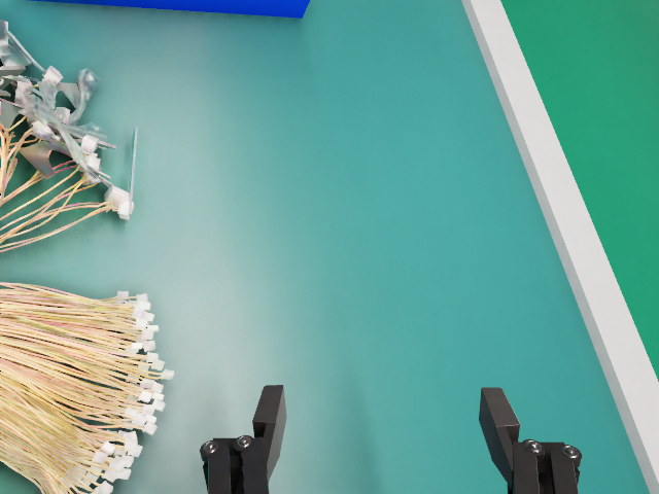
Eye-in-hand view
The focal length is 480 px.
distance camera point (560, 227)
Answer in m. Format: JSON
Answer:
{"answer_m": 0.362}
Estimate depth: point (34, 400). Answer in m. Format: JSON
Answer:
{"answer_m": 0.184}
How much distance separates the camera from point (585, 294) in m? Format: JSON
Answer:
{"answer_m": 0.345}
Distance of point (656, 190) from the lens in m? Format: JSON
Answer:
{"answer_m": 0.450}
